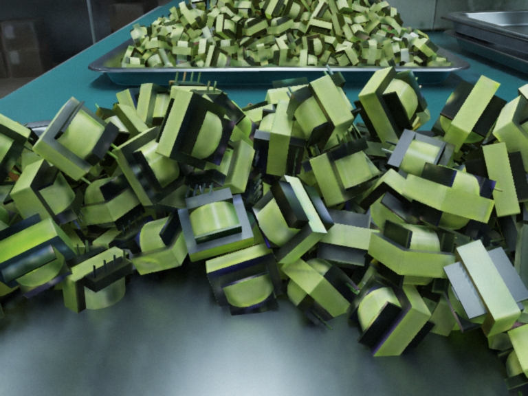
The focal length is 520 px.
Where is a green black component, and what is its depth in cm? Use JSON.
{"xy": [304, 215], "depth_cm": 17.1}
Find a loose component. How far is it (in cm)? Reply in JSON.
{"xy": [470, 202], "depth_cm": 16.1}
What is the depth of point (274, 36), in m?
0.562
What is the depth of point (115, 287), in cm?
18.6
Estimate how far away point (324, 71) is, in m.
0.191
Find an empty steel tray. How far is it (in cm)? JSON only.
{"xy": [510, 20], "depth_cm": 73.6}
